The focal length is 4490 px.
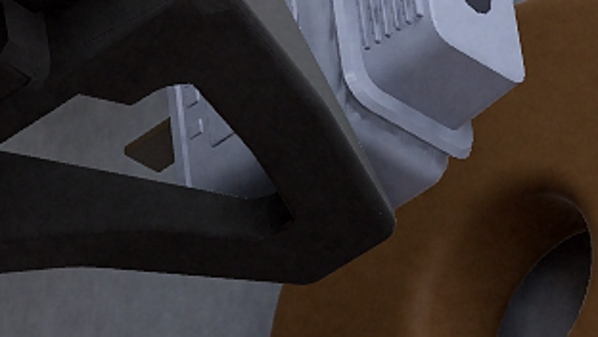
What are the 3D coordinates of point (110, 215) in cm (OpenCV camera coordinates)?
(-2.2, 0.5, 51.4)

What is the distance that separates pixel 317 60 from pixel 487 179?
5.2 centimetres

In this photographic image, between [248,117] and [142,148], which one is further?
[142,148]

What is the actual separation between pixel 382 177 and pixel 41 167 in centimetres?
4.2

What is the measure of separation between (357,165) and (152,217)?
2.4cm

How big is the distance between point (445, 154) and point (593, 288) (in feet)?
0.104

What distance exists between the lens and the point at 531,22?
576mm

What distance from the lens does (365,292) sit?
579 mm

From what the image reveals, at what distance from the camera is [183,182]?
0.533m

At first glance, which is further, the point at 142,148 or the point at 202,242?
the point at 142,148

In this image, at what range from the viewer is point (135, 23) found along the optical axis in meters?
0.465

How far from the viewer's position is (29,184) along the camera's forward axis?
510 millimetres

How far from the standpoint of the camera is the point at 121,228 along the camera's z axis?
1.686 ft

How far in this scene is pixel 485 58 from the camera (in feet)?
1.711

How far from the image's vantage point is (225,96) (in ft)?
1.601

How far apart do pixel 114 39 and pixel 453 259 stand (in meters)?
0.118

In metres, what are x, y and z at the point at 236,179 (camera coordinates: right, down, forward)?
(-0.007, 0.001, 0.529)

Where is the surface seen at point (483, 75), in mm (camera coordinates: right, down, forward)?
(22, -11, 523)

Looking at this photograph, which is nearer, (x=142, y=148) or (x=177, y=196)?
(x=177, y=196)

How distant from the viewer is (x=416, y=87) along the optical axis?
523mm
